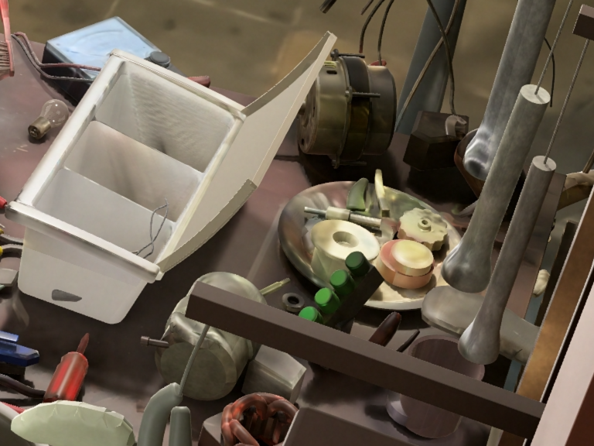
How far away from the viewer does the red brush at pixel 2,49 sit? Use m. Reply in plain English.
From the viewpoint of this photo, the red brush at pixel 2,49 is 1.90 m away.
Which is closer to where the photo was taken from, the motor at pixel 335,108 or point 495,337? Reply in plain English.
In the comparison between the motor at pixel 335,108 and point 495,337, the closer to the camera is point 495,337.
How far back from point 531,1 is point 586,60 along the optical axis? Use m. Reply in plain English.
The extra depth of point 586,60 over point 531,1 is 1.58 m.
